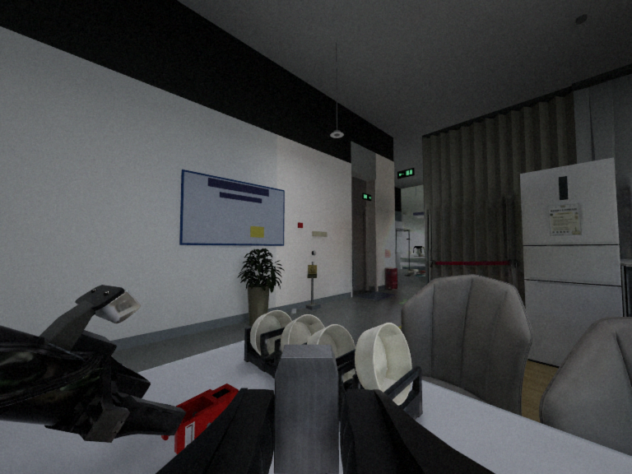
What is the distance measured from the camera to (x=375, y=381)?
13.22 inches

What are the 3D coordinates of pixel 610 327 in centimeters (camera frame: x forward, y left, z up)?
(46.1, -56.4, -17.3)

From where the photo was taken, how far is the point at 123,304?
229 millimetres

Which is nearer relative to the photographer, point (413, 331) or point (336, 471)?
point (336, 471)

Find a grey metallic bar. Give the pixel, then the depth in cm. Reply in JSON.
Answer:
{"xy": [305, 431], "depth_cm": 7.4}

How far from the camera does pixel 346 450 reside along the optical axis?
6.1 centimetres

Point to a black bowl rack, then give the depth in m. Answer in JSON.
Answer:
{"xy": [271, 362], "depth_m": 0.540}

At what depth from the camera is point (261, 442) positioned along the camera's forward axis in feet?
0.213

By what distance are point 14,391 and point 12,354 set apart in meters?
0.026

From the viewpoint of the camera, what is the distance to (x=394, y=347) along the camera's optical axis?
428 millimetres

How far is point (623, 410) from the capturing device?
15.75 inches

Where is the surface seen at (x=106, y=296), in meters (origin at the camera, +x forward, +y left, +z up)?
(0.228, 0.199, -0.057)

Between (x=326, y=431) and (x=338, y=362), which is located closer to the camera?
(x=326, y=431)

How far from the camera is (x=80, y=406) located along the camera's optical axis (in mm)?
201

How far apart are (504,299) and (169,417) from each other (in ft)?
3.544

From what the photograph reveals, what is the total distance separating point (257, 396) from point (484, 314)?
3.699 ft

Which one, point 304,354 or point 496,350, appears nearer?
point 304,354

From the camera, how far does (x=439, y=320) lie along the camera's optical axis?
3.481 feet

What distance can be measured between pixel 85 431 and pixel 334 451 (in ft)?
0.713
